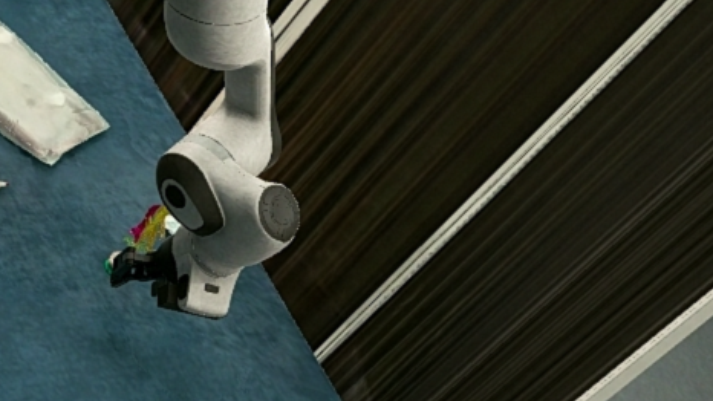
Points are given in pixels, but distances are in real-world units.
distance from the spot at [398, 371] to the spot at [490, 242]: 27 cm
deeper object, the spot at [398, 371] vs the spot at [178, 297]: the spot at [398, 371]
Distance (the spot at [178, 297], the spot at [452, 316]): 57 cm
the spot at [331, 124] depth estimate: 214 cm
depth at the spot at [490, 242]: 193 cm
